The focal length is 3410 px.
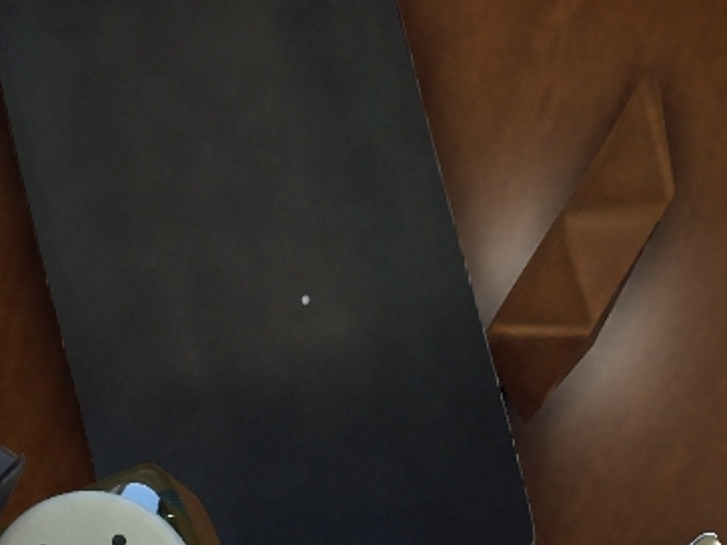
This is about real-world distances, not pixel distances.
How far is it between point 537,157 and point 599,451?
0.07m

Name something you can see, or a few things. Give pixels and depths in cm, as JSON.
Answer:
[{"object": "brown faceted block", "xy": [533, 351], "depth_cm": 83.0}]

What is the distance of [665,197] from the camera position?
0.84 meters

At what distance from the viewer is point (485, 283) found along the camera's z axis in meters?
0.85

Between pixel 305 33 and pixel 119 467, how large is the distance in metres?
0.12

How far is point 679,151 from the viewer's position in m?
0.85

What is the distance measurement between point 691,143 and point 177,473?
0.499 ft

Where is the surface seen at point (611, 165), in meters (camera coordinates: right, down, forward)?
(0.061, -0.026, 0.840)

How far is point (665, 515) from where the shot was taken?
84.1 cm

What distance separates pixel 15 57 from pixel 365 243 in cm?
9.9

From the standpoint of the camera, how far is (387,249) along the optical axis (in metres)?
0.84

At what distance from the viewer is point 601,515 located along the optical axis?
841mm

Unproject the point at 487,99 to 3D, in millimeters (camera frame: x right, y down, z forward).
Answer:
(31, -43, 854)

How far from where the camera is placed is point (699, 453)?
84.2 cm

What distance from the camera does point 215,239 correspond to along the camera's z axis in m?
0.84
